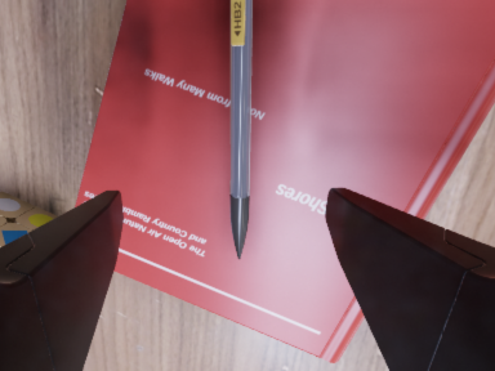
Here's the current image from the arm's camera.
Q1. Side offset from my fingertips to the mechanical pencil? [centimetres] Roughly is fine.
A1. right: 1cm

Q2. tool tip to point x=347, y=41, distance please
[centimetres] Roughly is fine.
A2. 9cm

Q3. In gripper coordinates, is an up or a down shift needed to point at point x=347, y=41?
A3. up

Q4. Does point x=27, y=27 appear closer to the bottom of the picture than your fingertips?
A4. no

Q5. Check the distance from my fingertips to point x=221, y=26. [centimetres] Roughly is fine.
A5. 8cm

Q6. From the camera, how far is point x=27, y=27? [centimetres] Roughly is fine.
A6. 21cm

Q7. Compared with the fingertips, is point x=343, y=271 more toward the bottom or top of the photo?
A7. bottom

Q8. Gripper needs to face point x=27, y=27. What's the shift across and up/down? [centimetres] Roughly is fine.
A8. left: 10cm, up: 4cm

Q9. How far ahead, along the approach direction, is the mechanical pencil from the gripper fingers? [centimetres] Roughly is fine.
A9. 5cm

